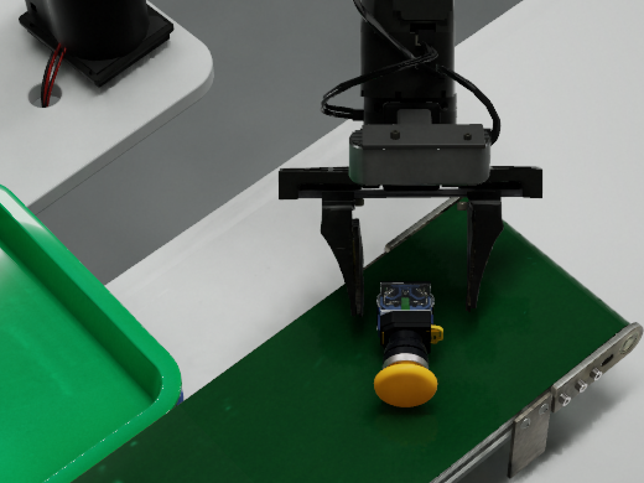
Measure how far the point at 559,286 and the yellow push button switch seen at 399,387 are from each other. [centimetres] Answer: ~13.9 cm
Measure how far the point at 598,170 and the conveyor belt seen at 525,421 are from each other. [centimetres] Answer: ~26.8 cm
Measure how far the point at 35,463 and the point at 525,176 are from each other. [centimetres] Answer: ~35.4 cm
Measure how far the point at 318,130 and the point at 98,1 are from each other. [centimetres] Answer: ~102.8 cm
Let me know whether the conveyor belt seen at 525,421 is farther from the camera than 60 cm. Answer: yes
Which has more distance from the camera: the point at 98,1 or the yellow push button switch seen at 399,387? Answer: the point at 98,1
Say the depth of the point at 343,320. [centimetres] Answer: ~116.8 cm
